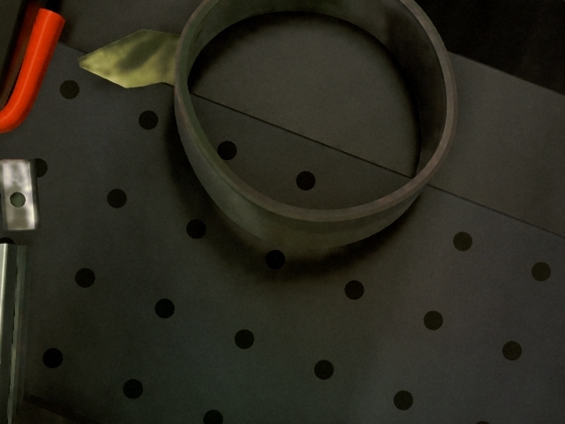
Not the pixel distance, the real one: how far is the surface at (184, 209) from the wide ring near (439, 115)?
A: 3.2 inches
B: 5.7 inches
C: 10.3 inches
A
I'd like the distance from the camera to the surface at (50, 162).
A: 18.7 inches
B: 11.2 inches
B
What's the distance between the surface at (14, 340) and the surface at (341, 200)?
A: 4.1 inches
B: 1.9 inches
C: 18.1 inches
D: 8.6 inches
A
